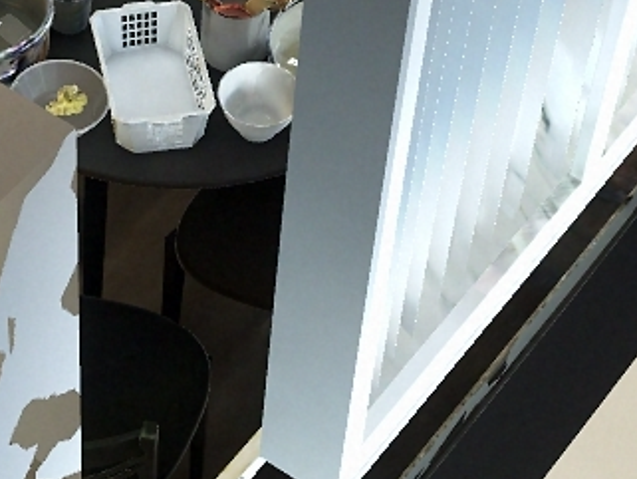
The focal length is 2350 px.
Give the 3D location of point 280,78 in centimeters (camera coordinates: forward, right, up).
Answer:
(437.6, -7.0, 29.9)

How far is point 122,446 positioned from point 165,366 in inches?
22.75

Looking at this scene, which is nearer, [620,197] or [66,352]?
[66,352]

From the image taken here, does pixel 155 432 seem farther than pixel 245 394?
No

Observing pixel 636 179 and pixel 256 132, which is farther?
pixel 636 179

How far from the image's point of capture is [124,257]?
16.864 feet

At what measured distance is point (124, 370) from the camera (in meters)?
4.376

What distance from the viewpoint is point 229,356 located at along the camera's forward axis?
4.998 meters

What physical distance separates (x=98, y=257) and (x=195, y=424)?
0.462 m

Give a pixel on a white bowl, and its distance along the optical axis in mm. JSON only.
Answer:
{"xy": [254, 86], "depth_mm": 4393}

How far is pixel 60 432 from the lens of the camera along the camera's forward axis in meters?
3.091

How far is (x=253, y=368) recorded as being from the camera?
196.22 inches

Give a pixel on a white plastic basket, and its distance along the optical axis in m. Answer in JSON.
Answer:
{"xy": [145, 106], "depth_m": 4.398}

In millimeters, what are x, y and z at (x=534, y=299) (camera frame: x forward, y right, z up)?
(5152, 471, -130)

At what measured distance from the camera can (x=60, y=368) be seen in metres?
2.887

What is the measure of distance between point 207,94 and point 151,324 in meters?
0.466

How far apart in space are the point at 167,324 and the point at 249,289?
0.602ft

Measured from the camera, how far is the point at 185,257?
15.010 ft

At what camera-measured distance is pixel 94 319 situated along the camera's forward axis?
4448 millimetres
